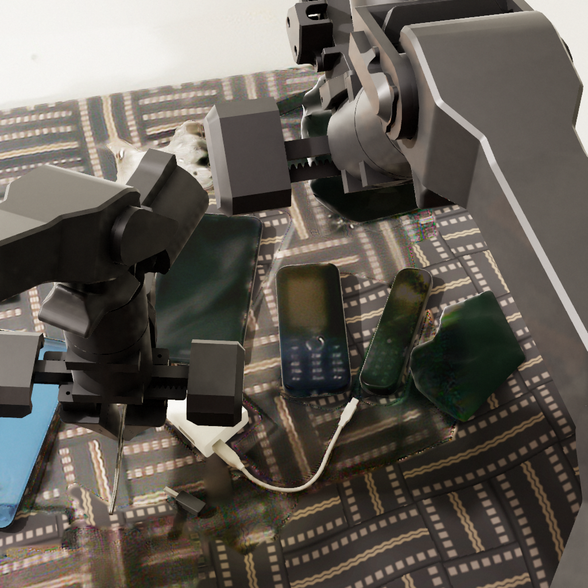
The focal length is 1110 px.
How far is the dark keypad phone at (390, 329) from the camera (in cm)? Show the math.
Actual size: about 3.4 cm
Endpoints: (377, 325), (415, 337)
Size in the image = sqrt((415 - 377)^2 + (337 - 325)^2) = 40 px
Distance = focal length * actual size / size in the image = 1110 * 3.4 / 40 = 94.3 cm
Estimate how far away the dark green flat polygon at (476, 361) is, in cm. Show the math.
Actual size: about 7.3 cm
Endpoints: (439, 325), (501, 384)
Size in the image = sqrt((501 - 439)^2 + (384 - 325)^2) = 86 px
Distance = focal length * actual size / size in the image = 1110 * 7.3 / 86 = 94.2 cm
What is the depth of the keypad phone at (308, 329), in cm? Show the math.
Actual size: about 5.7 cm
Endpoints: (279, 332), (345, 327)
Size in the image = sqrt((345 - 279)^2 + (332 - 327)^2) = 66 px
Distance = focal length * actual size / size in the image = 1110 * 5.7 / 66 = 95.9 cm
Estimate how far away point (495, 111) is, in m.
0.424
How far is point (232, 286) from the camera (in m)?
0.979
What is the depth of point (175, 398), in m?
0.786
